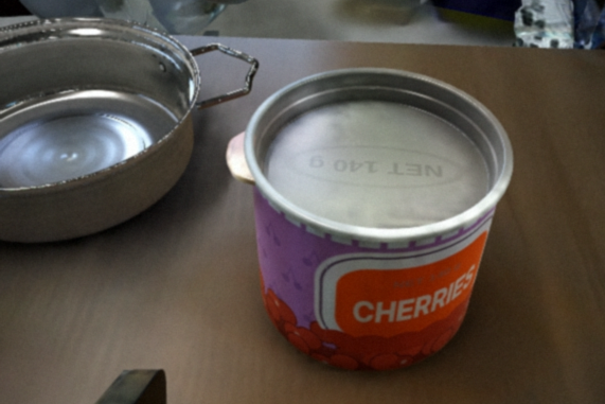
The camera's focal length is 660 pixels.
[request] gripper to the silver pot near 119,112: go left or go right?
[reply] left
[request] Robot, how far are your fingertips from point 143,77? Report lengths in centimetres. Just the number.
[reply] 17.6
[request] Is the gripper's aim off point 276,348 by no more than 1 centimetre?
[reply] No
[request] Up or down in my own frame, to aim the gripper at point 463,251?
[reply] up
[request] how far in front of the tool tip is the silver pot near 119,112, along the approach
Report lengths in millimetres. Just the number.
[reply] 130
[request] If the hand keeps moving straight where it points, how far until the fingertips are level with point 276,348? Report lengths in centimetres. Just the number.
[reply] 4.6
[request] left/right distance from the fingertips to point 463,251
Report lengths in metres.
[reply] 0.019 right
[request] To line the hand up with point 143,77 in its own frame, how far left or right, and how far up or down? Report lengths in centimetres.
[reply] 8.8 left, 7.1 up
